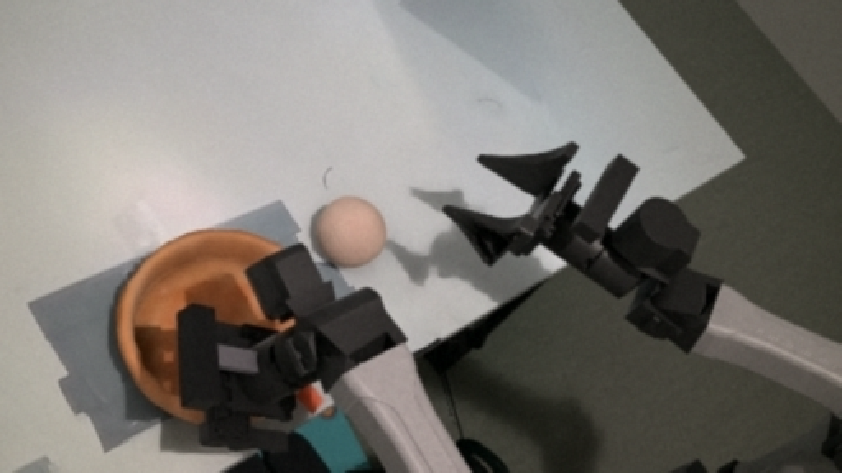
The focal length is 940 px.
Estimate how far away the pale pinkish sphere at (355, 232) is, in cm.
113.9
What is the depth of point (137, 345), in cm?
101.8
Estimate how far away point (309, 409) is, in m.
1.037
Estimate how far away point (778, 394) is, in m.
2.346
